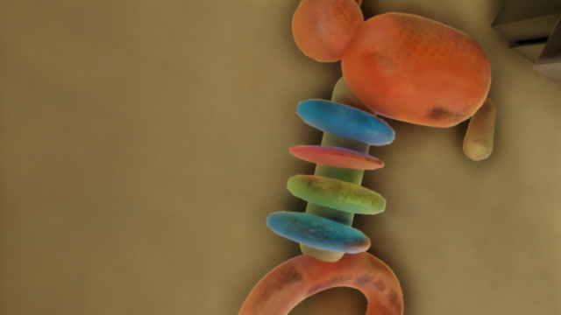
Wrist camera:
### Please tell me the depth of the orange ring rattle near (373, 54) as seen from the camera. Answer in centimetres. Just the number.
16

### What's the depth to the surface at (265, 235)? Answer in centimetres. Just the number.
19

### what depth is the surface at (428, 267) at
Answer in centimetres. Just the number.
20

### For the log: distance between the surface at (123, 35) and the orange ring rattle near (373, 54)? Answer in centimetres. Just the number.
7

